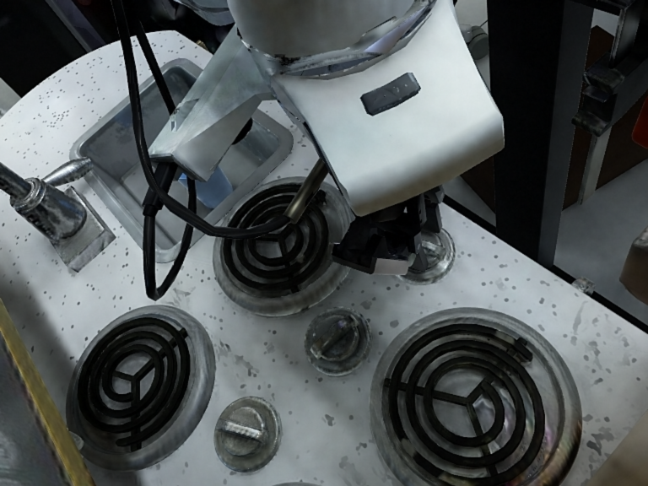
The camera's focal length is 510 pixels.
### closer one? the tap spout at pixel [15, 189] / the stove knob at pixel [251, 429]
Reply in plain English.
In the comparison between the tap spout at pixel [15, 189] and the stove knob at pixel [251, 429], the closer to the camera is the stove knob.

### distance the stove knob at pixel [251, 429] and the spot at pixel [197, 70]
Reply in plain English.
Measured point to point, the stove knob at pixel [251, 429] and the spot at pixel [197, 70] are 430 mm apart.

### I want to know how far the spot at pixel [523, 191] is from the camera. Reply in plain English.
The spot at pixel [523, 191] is at a depth of 678 mm.

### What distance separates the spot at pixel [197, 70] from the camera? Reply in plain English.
The range from the camera to the spot at pixel [197, 70] is 610 mm.

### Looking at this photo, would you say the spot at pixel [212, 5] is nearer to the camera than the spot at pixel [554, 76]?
No.

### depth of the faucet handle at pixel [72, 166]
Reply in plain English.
The distance between the camera and the faucet handle at pixel [72, 166] comes out to 541 mm.

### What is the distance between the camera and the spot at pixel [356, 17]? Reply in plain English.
From the lens, the spot at pixel [356, 17] is about 177 mm away.

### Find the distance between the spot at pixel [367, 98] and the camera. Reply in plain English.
The range from the camera to the spot at pixel [367, 98] is 188 mm.

